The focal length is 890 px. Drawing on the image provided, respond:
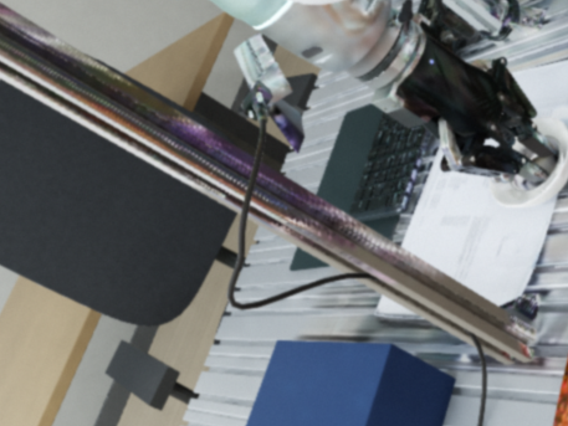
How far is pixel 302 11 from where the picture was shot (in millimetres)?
706

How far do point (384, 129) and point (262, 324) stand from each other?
0.31m

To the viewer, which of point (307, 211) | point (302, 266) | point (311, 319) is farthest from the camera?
point (302, 266)

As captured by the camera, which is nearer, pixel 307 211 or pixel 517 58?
pixel 307 211

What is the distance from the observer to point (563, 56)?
957mm

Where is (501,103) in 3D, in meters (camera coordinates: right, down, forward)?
(0.201, -0.101, 0.821)

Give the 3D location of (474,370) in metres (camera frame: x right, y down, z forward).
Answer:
(0.180, 0.149, 0.848)

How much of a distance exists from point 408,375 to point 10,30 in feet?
1.54

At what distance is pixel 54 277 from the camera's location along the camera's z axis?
1795mm

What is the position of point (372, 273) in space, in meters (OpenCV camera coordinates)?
(0.070, 0.048, 0.707)

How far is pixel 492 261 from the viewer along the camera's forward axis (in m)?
0.89

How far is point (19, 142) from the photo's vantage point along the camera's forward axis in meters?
1.78

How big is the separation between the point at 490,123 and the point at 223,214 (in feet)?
3.78

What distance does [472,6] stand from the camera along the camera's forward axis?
1017 mm

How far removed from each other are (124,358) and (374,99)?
3.451 ft

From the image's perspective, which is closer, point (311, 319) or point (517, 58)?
point (517, 58)

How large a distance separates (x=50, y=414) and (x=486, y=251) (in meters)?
1.19

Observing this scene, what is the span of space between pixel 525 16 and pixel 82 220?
1073 mm

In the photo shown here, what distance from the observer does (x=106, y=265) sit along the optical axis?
1.83 meters

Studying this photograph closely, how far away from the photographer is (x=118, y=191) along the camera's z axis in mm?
1841

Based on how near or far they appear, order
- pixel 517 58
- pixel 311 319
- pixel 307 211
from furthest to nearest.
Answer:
pixel 311 319
pixel 517 58
pixel 307 211

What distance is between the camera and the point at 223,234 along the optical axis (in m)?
1.91
